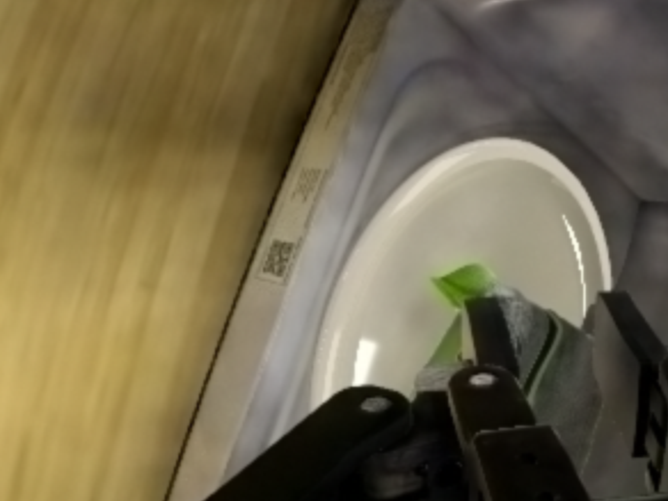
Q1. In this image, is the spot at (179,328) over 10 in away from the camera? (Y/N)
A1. Y

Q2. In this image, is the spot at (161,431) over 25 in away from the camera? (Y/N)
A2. N

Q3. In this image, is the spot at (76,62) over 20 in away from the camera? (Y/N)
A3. N

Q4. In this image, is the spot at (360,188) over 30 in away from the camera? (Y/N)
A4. N

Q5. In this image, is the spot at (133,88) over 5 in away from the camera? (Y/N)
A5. Y

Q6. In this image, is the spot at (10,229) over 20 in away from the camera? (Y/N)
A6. N

